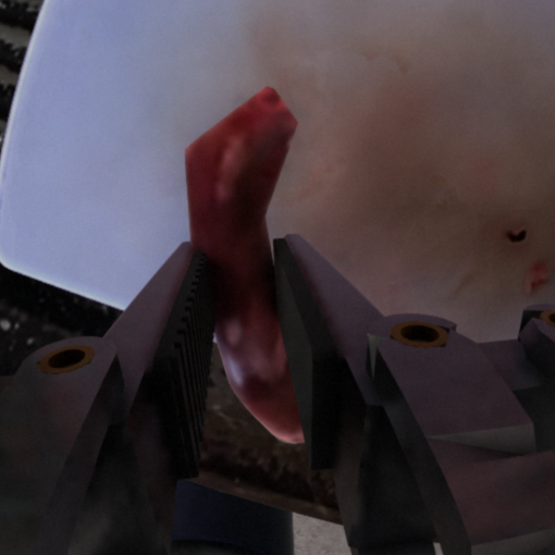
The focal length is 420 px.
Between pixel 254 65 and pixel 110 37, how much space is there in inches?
2.08

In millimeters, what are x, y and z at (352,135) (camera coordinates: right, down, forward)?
(27, -51, 146)

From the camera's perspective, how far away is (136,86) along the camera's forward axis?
0.14 metres

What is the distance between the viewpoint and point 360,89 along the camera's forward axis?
0.14 meters

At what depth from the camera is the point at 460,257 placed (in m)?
0.17

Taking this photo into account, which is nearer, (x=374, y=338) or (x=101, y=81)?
(x=374, y=338)

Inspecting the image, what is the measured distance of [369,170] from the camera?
0.15 meters

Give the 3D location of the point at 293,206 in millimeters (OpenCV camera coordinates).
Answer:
(6, -26, 155)

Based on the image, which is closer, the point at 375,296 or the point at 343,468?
the point at 343,468

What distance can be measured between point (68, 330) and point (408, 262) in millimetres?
159

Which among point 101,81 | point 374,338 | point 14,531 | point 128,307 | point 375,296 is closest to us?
point 14,531

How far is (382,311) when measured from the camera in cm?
17.2

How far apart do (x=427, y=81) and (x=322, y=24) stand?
4.2 cm

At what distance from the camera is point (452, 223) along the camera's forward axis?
6.28 inches

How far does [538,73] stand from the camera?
0.14 m

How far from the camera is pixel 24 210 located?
14.9 centimetres

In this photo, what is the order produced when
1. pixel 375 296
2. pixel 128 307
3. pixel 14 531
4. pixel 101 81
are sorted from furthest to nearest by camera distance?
pixel 375 296, pixel 101 81, pixel 128 307, pixel 14 531

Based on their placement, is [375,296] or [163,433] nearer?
[163,433]

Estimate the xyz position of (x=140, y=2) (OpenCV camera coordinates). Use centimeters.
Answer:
(-4.6, -9.9, 12.4)

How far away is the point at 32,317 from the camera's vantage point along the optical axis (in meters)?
0.18

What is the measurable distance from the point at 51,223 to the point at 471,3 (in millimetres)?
184

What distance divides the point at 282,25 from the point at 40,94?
9.1 cm

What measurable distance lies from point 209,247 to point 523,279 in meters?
0.15
